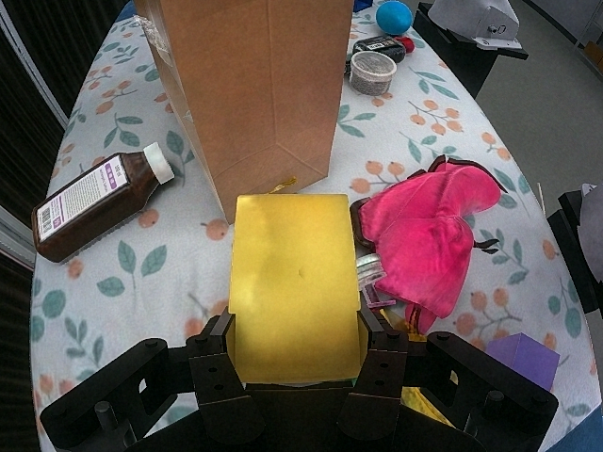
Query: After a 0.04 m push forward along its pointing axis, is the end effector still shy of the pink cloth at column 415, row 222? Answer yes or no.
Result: yes
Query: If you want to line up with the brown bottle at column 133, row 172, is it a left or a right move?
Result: left
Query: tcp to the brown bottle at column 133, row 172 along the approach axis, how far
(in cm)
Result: 12.2 cm
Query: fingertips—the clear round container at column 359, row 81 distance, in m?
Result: 0.316 m
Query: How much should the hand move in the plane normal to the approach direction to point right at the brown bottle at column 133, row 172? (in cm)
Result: left by 15.2 cm; up by 8.9 cm
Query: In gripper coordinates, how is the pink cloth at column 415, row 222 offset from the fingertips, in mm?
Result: right by 99 mm; up by 43 mm; forward by 96 mm
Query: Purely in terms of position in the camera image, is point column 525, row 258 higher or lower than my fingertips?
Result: higher
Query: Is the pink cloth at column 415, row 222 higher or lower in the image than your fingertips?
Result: higher
